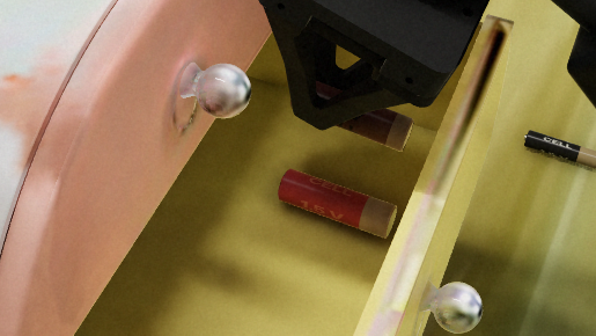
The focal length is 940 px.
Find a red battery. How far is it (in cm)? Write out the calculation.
Pixel: (366, 216)
Endpoints: (280, 182), (394, 223)
Size in pixels = sqrt((394 - 280)^2 + (223 - 182)^2) = 121 px
Real size ≈ 5.1 cm
Distance from the camera = focal length * real size / size in pixels = 940 * 5.1 / 121 = 39.6 cm
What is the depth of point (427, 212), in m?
0.314
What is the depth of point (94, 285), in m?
0.278
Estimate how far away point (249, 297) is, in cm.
37.0
